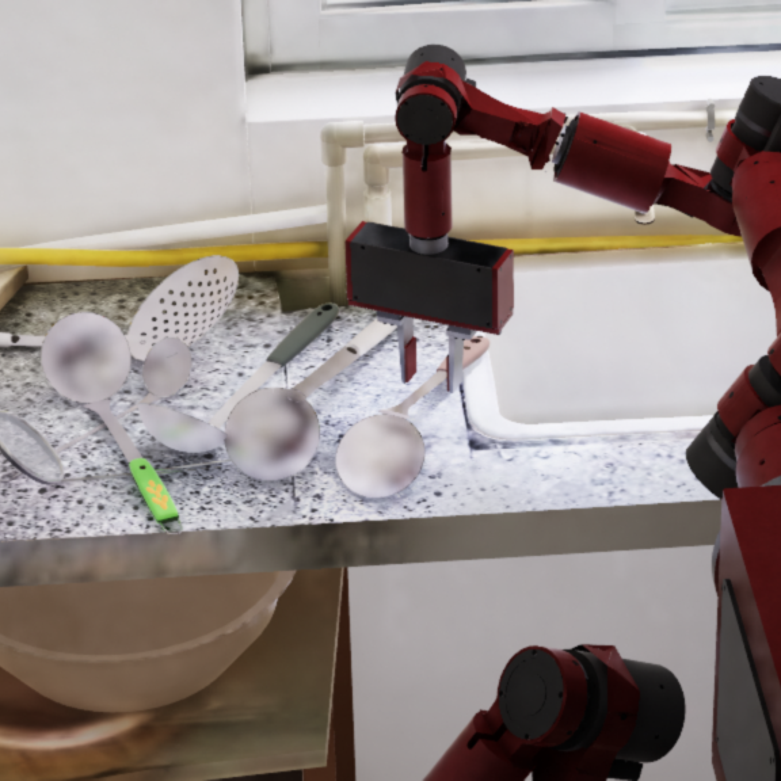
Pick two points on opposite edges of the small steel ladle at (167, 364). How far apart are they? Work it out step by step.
Real size ≈ 6.1 cm
Opposite edges: (165, 397), (169, 337)
Size in the image = √((169 - 165)² + (397 - 337)²) = 60 px
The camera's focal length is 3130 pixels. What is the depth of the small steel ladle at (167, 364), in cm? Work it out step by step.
Depth = focal length × real size / size in the image = 3130 × 6.1 / 60 = 318.2 cm
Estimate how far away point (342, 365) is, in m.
3.147
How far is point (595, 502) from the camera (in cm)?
299.2
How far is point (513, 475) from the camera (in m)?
3.037
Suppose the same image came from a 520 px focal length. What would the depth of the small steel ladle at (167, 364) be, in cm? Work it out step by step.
Depth = focal length × real size / size in the image = 520 × 6.1 / 60 = 52.9 cm
